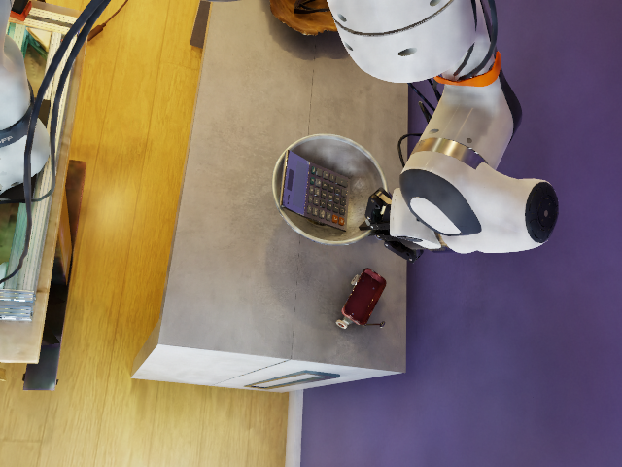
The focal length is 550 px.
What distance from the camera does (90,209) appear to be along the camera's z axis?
164.4 cm

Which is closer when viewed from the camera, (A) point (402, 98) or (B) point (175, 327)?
(B) point (175, 327)

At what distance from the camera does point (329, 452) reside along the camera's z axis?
137.6cm

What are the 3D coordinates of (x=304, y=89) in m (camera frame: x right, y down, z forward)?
(-0.013, -0.291, 1.120)

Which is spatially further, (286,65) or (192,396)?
(192,396)

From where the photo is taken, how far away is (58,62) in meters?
0.360

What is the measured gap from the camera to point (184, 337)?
89.0cm

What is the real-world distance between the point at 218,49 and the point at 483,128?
643 millimetres

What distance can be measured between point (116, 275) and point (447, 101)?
1244 millimetres

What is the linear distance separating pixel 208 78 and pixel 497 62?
0.622 metres

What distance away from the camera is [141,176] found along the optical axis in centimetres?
172.8

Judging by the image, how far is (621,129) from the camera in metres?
0.684

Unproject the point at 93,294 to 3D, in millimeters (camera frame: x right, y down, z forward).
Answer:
(-620, 173, 1575)

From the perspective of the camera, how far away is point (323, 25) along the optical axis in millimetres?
1138

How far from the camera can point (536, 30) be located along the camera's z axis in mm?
866

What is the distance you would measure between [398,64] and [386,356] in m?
0.673

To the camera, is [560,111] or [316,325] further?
[316,325]
